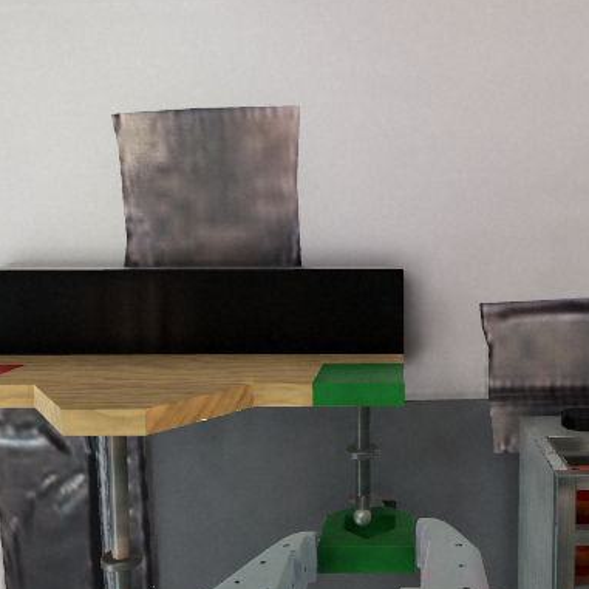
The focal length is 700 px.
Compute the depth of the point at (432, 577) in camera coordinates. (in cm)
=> ~14.1 cm
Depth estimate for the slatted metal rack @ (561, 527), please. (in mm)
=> ~167 mm
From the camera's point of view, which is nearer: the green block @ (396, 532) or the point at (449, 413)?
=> the green block @ (396, 532)
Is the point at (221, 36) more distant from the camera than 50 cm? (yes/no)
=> no
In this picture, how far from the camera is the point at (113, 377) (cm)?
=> ~19.2 cm
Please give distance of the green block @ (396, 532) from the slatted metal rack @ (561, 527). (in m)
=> ~0.042 m
